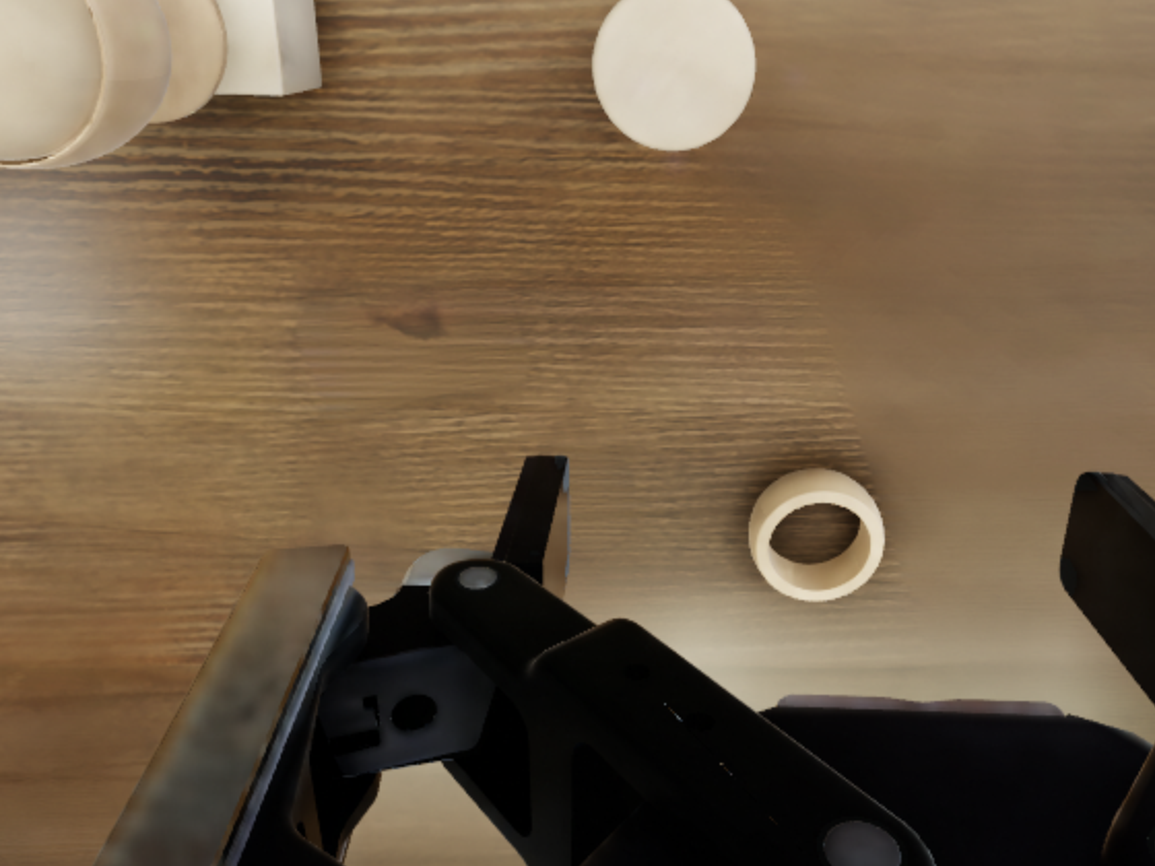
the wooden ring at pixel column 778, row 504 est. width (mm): 43
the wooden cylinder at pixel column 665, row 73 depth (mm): 165
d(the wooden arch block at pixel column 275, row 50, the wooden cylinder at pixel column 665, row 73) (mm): 111
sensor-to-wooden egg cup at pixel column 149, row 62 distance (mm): 179
